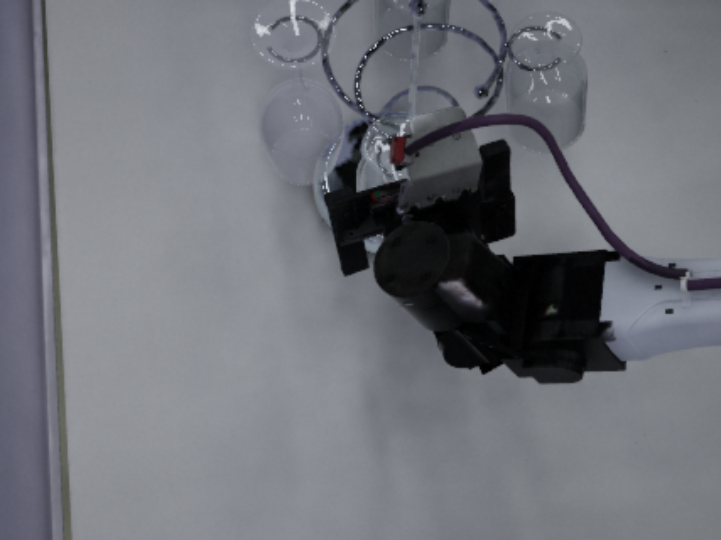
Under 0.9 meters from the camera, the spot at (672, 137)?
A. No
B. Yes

A

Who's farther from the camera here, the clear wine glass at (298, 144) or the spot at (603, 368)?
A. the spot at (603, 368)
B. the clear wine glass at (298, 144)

B

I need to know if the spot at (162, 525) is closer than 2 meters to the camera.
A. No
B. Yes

B

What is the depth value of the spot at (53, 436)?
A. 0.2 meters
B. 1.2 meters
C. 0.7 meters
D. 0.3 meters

B

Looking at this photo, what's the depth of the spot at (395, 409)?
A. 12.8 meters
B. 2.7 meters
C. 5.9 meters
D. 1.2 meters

D

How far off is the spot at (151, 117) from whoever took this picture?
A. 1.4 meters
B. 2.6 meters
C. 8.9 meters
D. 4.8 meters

A

